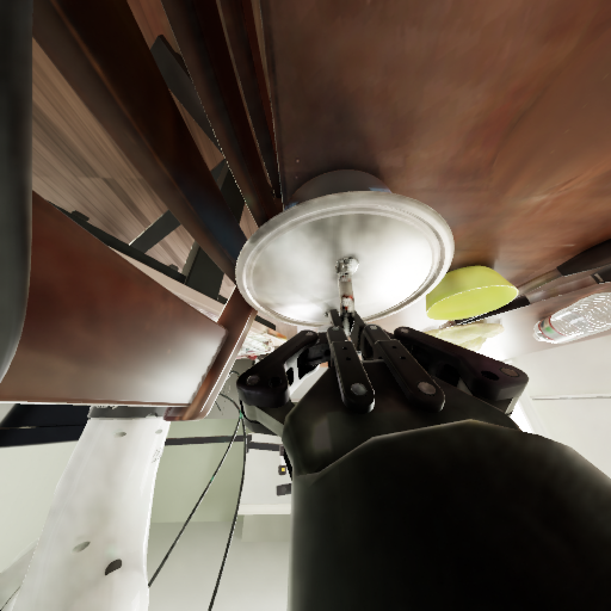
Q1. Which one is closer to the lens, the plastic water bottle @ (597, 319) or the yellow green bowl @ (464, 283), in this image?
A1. The yellow green bowl

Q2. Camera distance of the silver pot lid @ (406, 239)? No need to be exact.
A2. 13 cm

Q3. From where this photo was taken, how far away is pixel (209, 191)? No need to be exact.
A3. 15 cm

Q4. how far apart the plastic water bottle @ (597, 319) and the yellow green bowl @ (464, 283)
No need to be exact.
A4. 33 cm

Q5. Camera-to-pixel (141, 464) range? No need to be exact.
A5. 27 cm

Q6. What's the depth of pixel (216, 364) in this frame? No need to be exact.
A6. 18 cm

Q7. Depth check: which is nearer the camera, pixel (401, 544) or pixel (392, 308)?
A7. Pixel (401, 544)

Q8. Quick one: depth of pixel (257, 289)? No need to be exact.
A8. 18 cm

